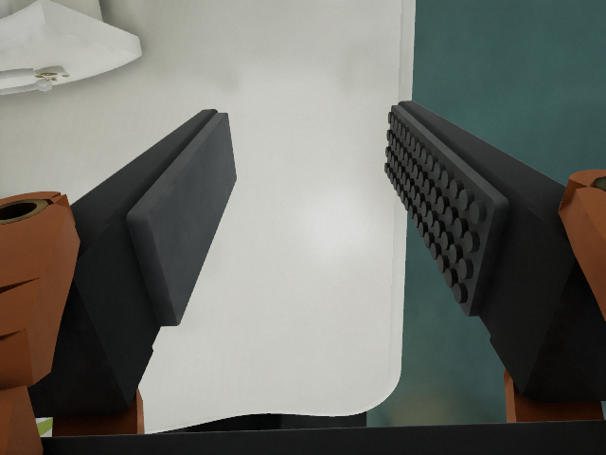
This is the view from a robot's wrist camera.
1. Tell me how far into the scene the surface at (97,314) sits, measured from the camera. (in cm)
4.2 centimeters.
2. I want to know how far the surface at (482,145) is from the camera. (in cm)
6.6 centimeters.
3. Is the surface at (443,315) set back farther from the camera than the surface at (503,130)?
Yes.
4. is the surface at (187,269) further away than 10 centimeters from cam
No.
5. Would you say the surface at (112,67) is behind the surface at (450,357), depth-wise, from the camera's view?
No.
